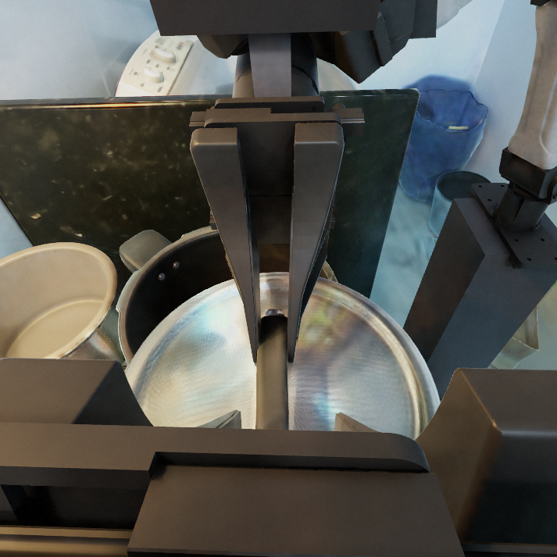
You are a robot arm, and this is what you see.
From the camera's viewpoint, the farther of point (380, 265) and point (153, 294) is point (380, 265).
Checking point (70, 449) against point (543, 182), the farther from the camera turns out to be point (543, 182).
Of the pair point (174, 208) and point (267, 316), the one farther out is point (174, 208).
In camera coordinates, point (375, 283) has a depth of 1.704 m.
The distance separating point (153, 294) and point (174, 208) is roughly 0.294 m.
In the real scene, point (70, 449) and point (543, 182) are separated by 0.589 m, point to point.
